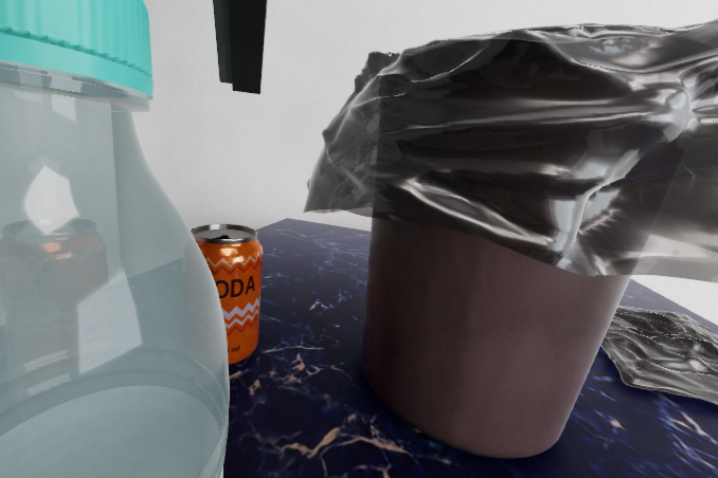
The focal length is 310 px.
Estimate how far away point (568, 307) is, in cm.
17.0
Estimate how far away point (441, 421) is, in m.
0.207
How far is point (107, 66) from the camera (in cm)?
4.7
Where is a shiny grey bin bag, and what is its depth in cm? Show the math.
Position in the image: (639, 135)
Endpoints: (513, 29), (513, 250)
Apparent size = 250 - 29 = 221 px
True size ~ 9.0 cm
Distance = focal length * true size / apparent size = 310 * 9.0 / 221 = 12.6 cm
